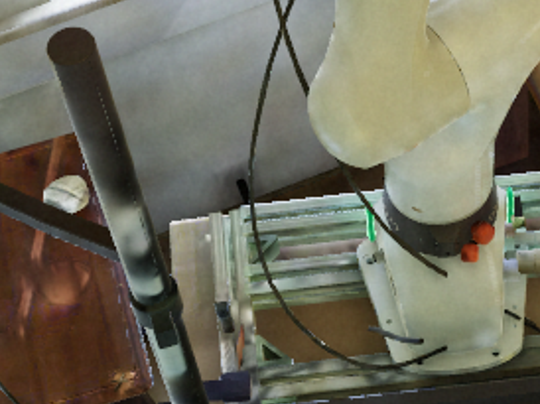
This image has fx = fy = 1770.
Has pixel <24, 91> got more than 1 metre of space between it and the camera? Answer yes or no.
Yes.
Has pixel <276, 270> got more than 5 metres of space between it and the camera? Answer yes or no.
No.
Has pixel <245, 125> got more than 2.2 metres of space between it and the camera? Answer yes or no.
Yes.
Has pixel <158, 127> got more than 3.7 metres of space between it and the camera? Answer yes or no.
No.
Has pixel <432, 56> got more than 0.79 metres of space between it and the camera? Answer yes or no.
Yes.
